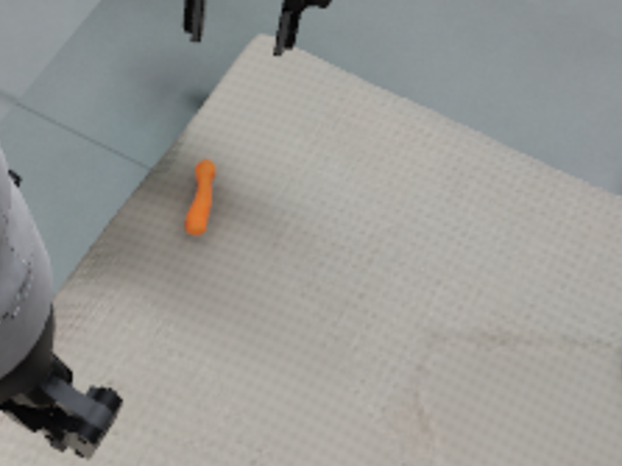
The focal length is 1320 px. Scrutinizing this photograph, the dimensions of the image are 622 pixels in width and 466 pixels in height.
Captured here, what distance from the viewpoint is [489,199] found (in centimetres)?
110.0

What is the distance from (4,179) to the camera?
426 mm

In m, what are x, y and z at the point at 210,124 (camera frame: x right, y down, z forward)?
(-0.083, -0.090, 1.099)

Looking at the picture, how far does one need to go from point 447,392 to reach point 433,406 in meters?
0.02

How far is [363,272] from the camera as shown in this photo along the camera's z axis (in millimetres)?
1035

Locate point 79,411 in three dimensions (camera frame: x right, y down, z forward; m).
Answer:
(-0.101, 0.078, 0.568)

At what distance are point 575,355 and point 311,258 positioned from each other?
21.1cm

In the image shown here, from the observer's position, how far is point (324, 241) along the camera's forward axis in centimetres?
104.6

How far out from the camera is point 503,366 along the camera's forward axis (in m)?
1.00

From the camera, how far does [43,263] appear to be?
1.628 ft

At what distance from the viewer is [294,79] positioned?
1144 millimetres

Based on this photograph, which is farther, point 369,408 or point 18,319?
point 369,408

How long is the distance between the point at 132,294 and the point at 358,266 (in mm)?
179

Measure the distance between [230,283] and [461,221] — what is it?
0.20 metres

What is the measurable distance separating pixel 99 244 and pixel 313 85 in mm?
252

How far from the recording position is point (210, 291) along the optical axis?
1000 millimetres

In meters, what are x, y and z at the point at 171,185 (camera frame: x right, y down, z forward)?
(-0.111, -0.038, 1.054)

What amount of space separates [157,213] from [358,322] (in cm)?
17.9

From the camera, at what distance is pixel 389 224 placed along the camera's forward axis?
1.07 meters
